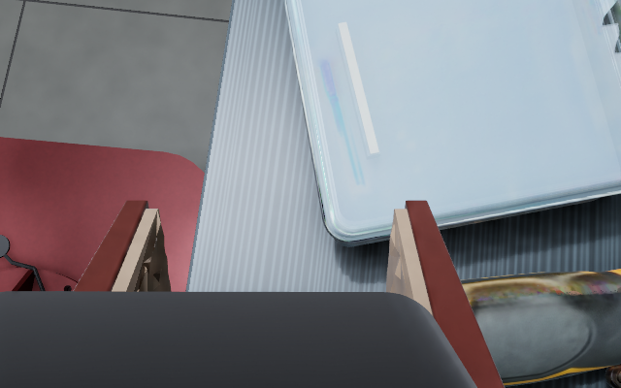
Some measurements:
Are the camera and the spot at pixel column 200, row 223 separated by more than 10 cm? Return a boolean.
True

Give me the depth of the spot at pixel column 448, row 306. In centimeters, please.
8.2

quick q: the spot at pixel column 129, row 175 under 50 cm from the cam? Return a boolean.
False

